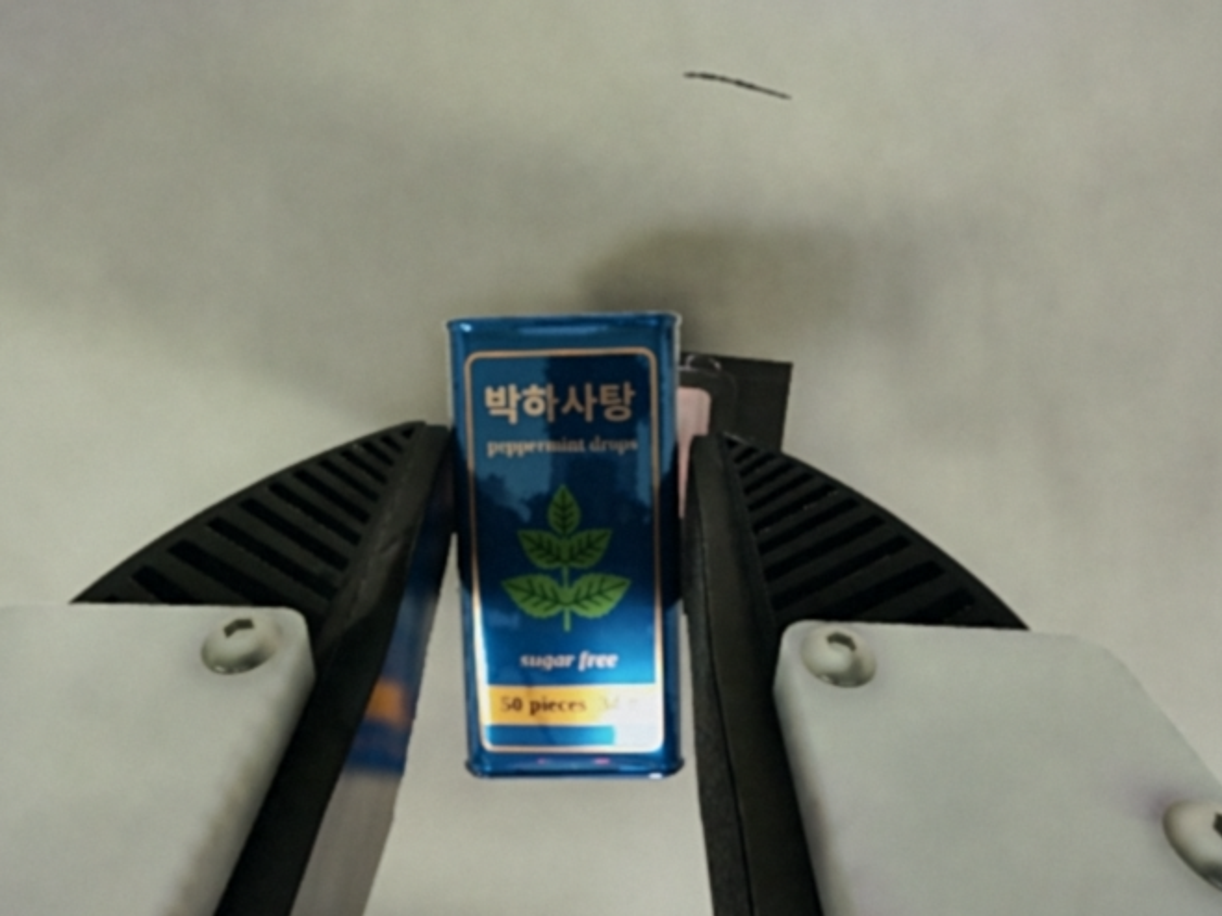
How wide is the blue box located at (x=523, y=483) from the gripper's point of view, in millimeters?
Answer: 37 millimeters
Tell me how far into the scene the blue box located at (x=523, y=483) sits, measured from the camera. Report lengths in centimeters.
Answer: 10.9 centimeters
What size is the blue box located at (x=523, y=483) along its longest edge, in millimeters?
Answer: 78 millimeters
